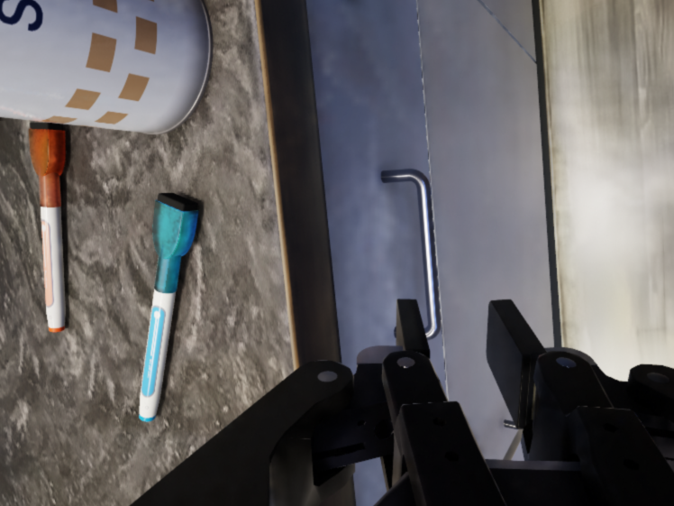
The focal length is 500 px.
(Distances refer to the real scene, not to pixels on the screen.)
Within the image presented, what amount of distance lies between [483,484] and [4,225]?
1.138 ft

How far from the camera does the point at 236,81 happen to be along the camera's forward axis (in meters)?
0.21

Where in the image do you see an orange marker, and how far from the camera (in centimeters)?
(50,243), 28.4 centimeters

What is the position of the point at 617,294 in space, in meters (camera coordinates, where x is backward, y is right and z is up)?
(-0.917, 0.509, -0.075)

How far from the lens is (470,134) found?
1.614ft

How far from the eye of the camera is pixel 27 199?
0.31m

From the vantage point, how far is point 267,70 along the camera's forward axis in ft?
0.68

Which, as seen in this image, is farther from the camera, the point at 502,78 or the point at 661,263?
the point at 661,263

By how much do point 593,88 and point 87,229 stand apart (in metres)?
0.90

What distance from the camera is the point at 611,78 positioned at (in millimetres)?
883

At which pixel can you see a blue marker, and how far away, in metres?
[163,328], 0.245 metres

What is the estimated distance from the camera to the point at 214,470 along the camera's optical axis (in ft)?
0.28

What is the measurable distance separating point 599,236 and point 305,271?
33.63 inches

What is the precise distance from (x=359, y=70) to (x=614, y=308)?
82.0 centimetres

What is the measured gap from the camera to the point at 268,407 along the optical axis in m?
0.10

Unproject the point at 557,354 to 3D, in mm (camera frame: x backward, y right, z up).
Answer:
(-122, 53, -25)

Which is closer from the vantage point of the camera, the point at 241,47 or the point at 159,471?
the point at 241,47

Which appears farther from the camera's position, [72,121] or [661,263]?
[661,263]

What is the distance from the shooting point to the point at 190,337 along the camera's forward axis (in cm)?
24.8
